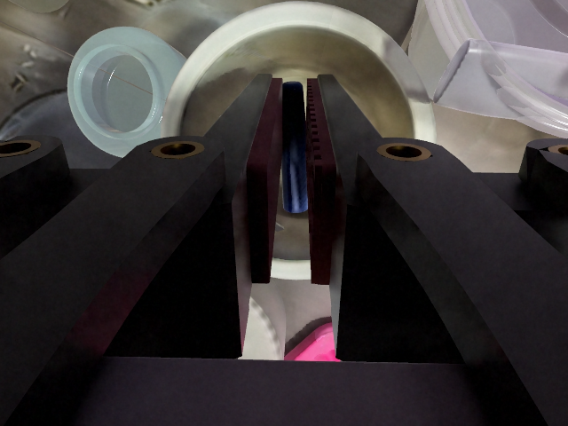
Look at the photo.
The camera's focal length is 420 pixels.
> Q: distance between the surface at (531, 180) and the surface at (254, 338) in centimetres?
~12.6 cm.
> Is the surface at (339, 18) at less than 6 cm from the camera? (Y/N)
N.
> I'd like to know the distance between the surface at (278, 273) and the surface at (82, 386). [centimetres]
~10.4 cm.
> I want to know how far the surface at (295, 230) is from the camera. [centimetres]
~16.9 cm.
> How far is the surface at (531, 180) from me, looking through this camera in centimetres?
~4.8 cm.
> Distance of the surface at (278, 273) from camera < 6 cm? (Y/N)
N.
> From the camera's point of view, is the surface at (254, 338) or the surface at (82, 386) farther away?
The surface at (254, 338).
